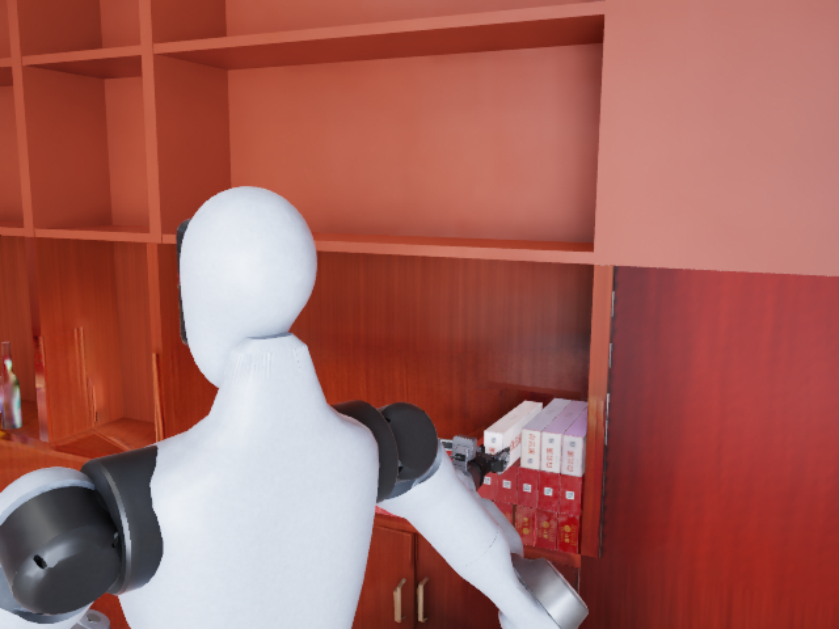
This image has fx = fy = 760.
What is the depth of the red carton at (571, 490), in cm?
175.4
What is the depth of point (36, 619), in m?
0.69
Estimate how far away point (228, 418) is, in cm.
75.9
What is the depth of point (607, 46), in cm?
151.2
